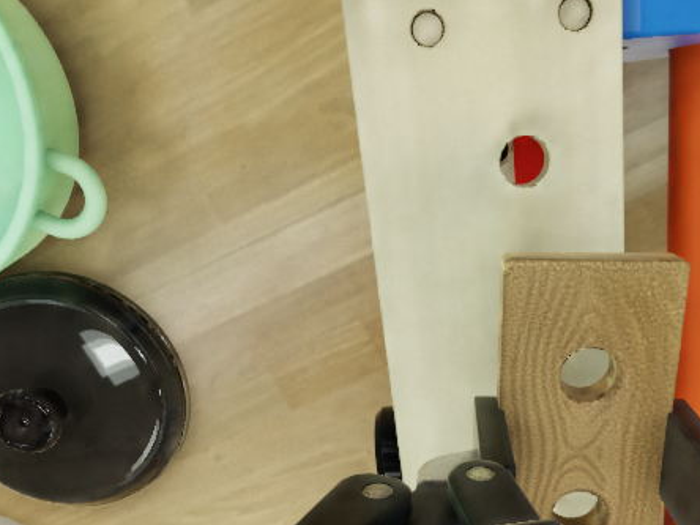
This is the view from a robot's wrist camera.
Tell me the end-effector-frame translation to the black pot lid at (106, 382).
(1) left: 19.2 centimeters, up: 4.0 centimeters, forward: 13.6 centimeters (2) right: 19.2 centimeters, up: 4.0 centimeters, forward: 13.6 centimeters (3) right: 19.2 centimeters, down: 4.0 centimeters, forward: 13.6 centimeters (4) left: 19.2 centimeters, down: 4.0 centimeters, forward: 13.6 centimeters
(4) left: 19.2 centimeters, down: 4.0 centimeters, forward: 13.6 centimeters
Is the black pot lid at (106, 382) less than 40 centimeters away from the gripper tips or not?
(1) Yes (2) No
(1) Yes
